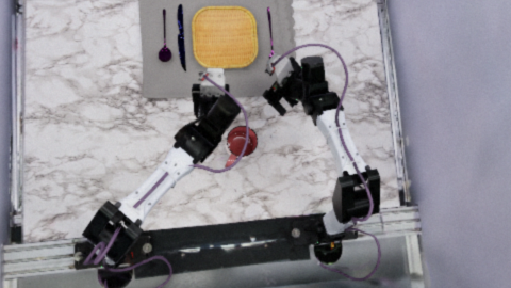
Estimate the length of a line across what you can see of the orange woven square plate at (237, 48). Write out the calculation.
Actual size ≈ 20.2 cm
Opposite edges: (191, 37), (257, 37)
Size in the image = 257 − 191 = 66 px
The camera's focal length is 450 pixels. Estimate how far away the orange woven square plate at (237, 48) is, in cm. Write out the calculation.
Distance from the camera = focal length × actual size / size in the image = 450 × 20.2 / 66 = 137.7 cm
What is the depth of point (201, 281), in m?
1.298
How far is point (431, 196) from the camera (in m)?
1.358
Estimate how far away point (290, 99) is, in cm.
124.1
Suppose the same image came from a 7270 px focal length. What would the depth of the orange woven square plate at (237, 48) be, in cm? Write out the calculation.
Distance from the camera = focal length × actual size / size in the image = 7270 × 20.2 / 66 = 2225.1 cm
